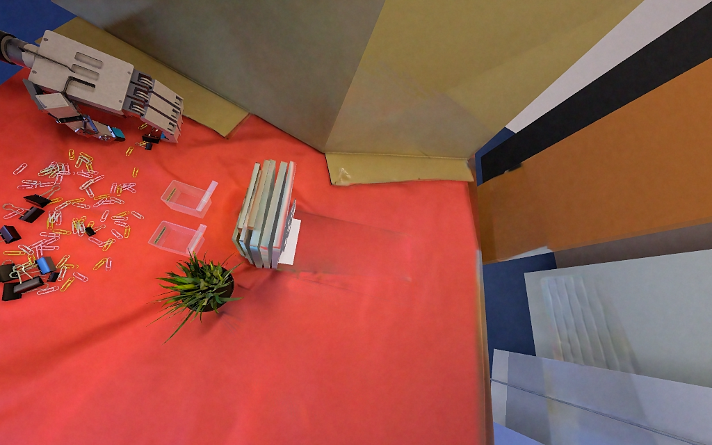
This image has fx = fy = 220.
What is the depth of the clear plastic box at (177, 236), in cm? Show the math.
True size ≈ 6.0 cm
Opposite edges: (173, 253), (180, 226)
Size in the image = √((180 − 173)² + (253 − 226)²) = 28 px
Depth = focal length × true size ÷ size in the image = 220 × 6.0 ÷ 28 = 47.1 cm
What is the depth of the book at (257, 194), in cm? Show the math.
True size ≈ 14.2 cm
Opposite edges: (248, 232), (266, 160)
Size in the image = √((266 − 248)² + (232 − 160)²) = 74 px
Depth = focal length × true size ÷ size in the image = 220 × 14.2 ÷ 74 = 42.2 cm
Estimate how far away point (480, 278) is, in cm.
84.4
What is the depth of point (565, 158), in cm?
93.4
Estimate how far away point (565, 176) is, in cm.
91.1
